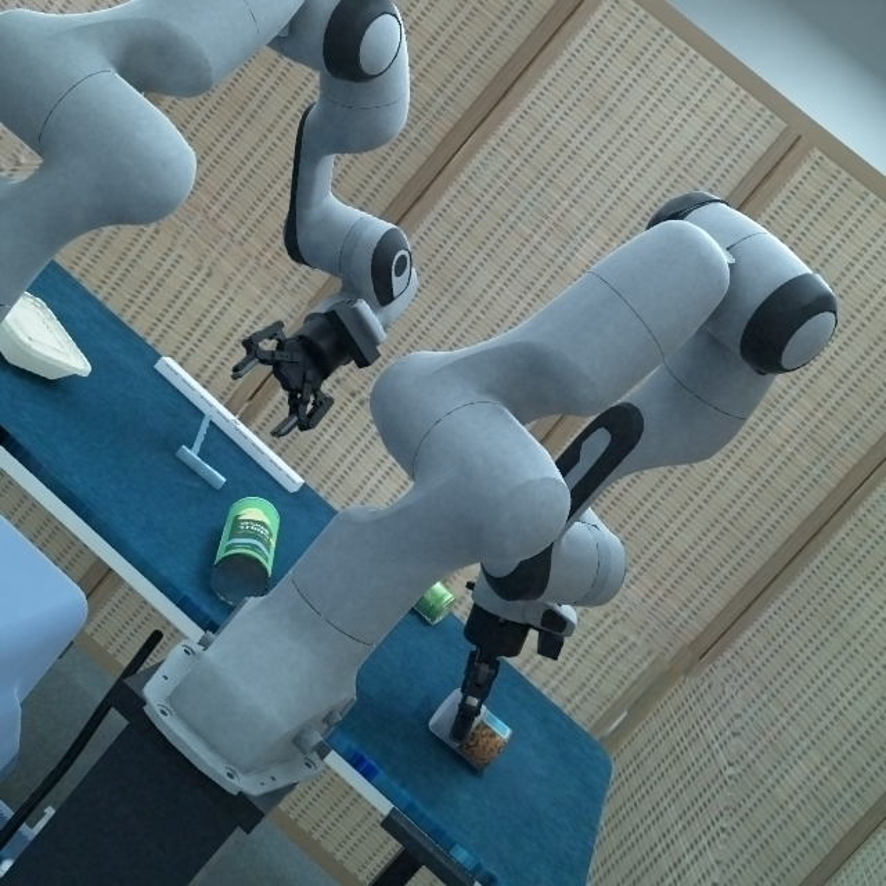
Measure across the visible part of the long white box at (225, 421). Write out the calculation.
Real size: about 31.1 cm
Endpoints: (159, 359), (298, 488)
Size in pixels = sqrt((298 - 159)^2 + (488 - 359)^2) = 190 px
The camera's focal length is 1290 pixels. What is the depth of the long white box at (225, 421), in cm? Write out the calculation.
Distance from the camera = focal length * real size / size in pixels = 1290 * 31.1 / 190 = 211.2 cm
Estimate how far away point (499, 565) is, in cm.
140.2
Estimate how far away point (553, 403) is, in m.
1.192
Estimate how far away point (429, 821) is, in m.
1.393
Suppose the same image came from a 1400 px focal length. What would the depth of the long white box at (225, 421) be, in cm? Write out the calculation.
Distance from the camera = focal length * real size / size in pixels = 1400 * 31.1 / 190 = 229.2 cm
